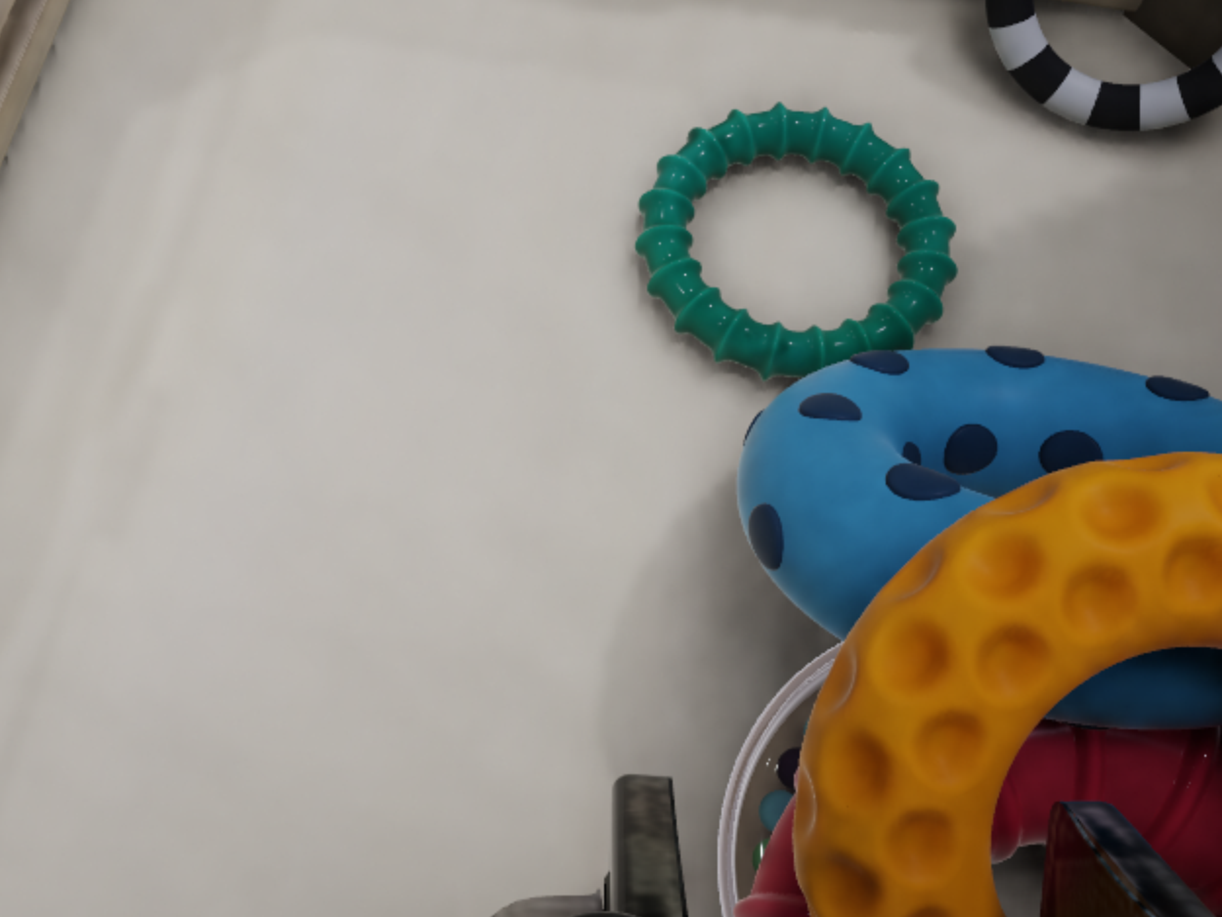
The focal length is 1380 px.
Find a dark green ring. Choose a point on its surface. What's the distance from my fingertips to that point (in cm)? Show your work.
Where the fingertips would meet: pixel (849, 856), depth ≈ 16.5 cm
Dark green ring: pixel (751, 347), depth ≈ 26.1 cm
Forward = object depth - fingertip depth = 26.1 - 16.5 = 9.6 cm
Right of the fingertips ≈ 0.2 cm
Down from the fingertips ≈ -6.8 cm
Straight-line distance = √(forward² + right² + down²) = √(9.6² + 0.2² + (-6.8)²) = 11.8 cm
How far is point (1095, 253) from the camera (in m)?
0.285
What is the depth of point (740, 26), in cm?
30.7
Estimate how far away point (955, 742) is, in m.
0.153
